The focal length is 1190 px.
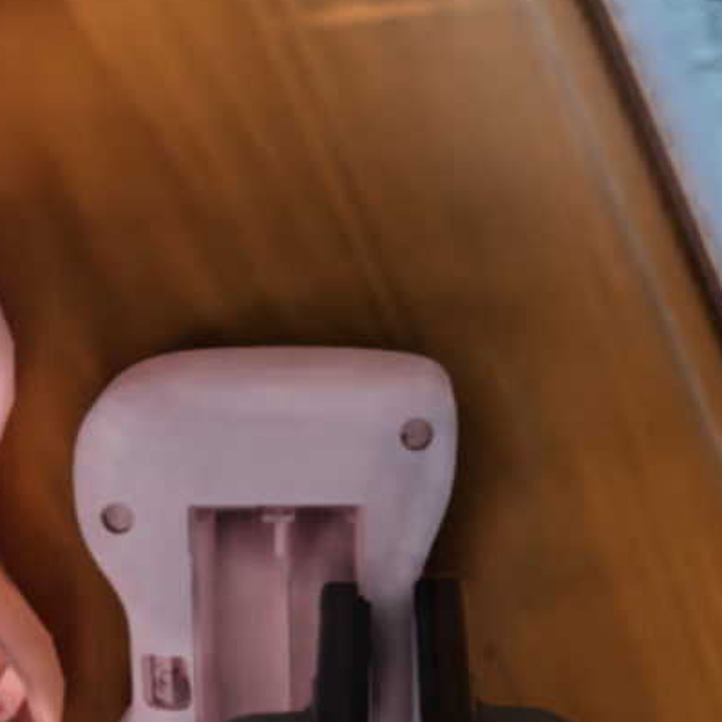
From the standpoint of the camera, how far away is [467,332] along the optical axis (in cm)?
17.6

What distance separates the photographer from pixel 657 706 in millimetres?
193

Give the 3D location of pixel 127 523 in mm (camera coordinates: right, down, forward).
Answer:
(-31, 22, 162)

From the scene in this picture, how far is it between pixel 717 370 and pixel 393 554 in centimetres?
5.7

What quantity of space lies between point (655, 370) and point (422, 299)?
0.037 meters

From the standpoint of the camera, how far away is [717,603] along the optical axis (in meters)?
0.188

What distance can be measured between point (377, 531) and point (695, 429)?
0.054 meters

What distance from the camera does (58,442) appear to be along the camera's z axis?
182 mm

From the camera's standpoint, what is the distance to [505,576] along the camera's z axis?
0.613 ft

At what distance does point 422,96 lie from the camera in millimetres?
167

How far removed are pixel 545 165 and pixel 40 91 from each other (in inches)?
2.87

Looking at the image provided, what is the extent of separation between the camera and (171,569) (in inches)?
6.37

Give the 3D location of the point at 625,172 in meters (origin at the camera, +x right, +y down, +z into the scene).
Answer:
(0.038, -0.027, 0.169)

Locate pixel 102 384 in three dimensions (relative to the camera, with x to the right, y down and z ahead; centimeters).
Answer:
(-3.9, 0.3, 17.9)

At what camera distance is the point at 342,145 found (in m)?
0.169

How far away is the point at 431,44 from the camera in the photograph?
165 millimetres

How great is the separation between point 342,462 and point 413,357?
0.021 meters
